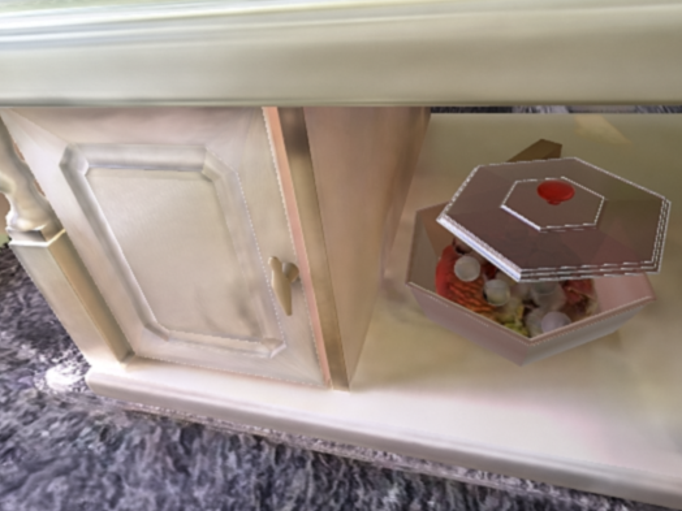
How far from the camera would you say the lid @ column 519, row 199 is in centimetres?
54.1 cm

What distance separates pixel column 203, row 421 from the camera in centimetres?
54.4 cm

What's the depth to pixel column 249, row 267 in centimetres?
39.5 cm

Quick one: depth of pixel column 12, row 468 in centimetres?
52.7 cm

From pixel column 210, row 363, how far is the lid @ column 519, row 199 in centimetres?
38.2 cm

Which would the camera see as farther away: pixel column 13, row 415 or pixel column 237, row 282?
pixel column 13, row 415

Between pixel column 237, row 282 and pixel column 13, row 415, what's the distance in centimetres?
38.6 cm

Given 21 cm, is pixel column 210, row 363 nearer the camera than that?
no

